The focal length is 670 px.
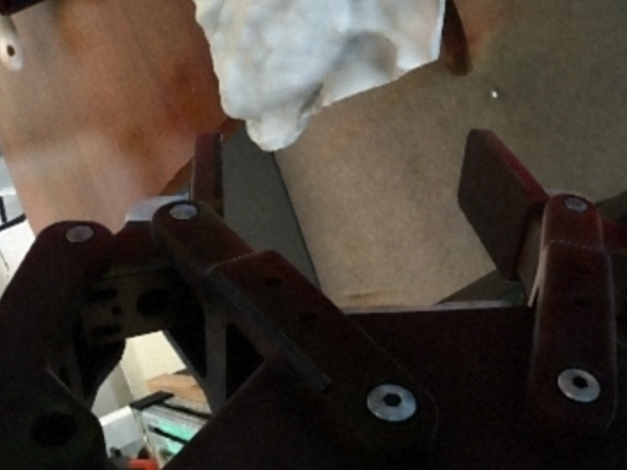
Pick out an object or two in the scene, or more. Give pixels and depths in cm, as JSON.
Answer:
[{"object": "white crumpled paper towel", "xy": [350, 23], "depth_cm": 24.5}]

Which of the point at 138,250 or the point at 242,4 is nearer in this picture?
the point at 138,250

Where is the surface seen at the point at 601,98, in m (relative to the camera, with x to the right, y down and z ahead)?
(0.443, -0.201, 0.953)

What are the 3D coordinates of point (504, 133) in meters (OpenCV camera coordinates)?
(0.330, -0.170, 1.118)

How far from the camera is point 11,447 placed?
7.1 centimetres

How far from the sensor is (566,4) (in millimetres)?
941

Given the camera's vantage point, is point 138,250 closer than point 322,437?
No

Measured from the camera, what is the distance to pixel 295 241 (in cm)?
168.8

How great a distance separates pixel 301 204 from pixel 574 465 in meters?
1.567

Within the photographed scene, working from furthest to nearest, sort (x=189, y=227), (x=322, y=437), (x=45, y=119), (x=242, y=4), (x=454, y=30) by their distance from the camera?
(x=454, y=30) → (x=45, y=119) → (x=242, y=4) → (x=189, y=227) → (x=322, y=437)

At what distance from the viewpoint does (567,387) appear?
0.080 meters

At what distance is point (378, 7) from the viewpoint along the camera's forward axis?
242 mm

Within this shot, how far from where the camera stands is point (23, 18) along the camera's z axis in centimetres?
54.6

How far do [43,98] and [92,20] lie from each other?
0.543ft

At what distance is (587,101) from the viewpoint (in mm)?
974

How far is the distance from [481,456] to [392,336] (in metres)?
0.024

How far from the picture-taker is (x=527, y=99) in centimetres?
105.9

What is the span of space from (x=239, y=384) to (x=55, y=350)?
0.101ft
